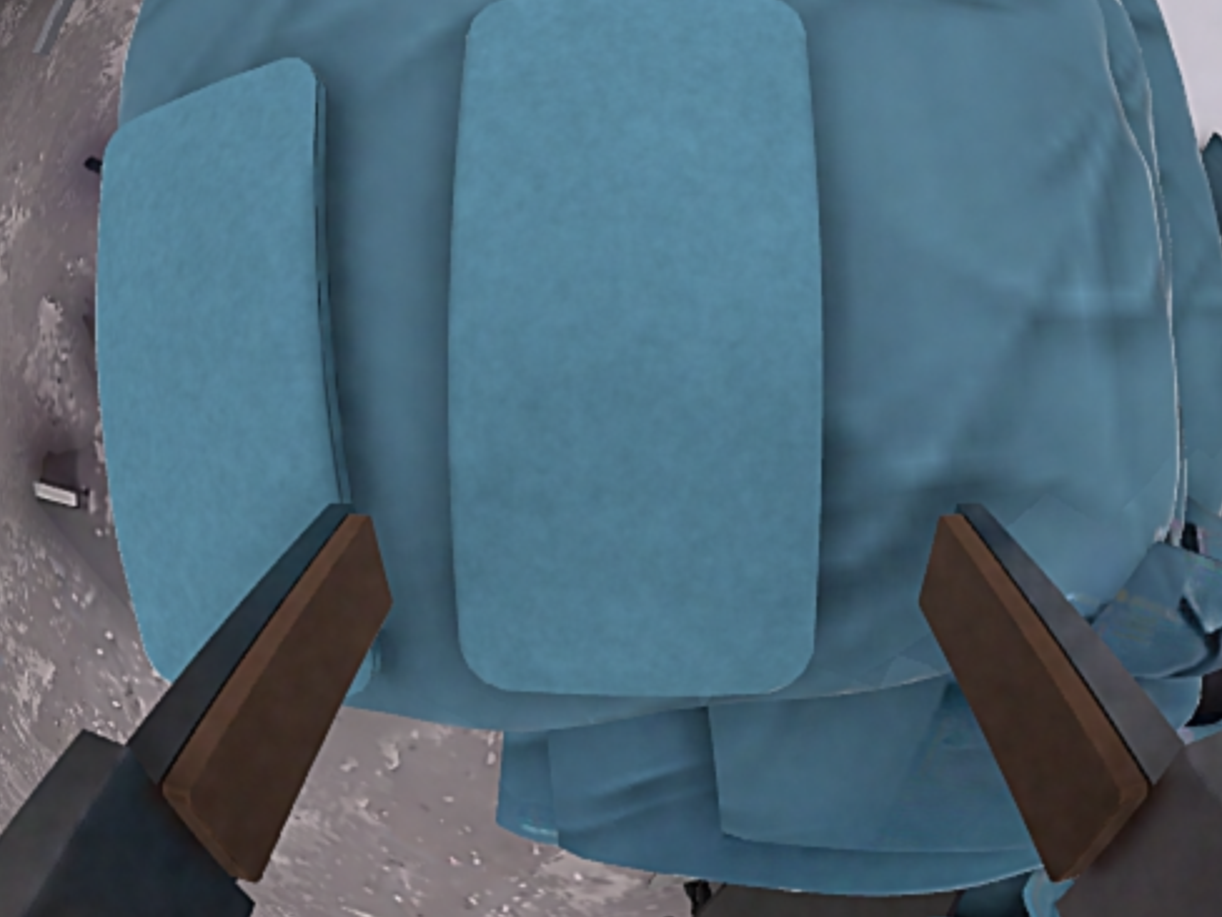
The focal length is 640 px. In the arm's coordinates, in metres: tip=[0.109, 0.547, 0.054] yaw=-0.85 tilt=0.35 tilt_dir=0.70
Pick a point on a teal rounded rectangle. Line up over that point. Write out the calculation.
Teal rounded rectangle: at (607, 286)
Going straight down, the gripper lands at: (654, 541)
Offset right in the picture ≈ -0.006 m
Offset up in the picture ≈ 0.039 m
Picture right, in the arm's axes = (cos(yaw), sin(yaw)) = (cos(-0.85), sin(-0.85)) = (0.660, -0.751)
Picture up, in the arm's axes = (-sin(yaw), cos(yaw)) = (0.751, 0.660)
Move = offset right × picture right + offset up × picture up = -0.006 × (0.660, -0.751) + 0.039 × (0.751, 0.660) = (0.025, 0.030) m
Goal = tip + move = (0.109, 0.547) + (0.025, 0.030) = (0.134, 0.577) m
Length of the move = √(0.025² + 0.030²) = 0.039 m
Lined up to begin with (within 0.02 m)? 0.039 ≥ 0.02, so no
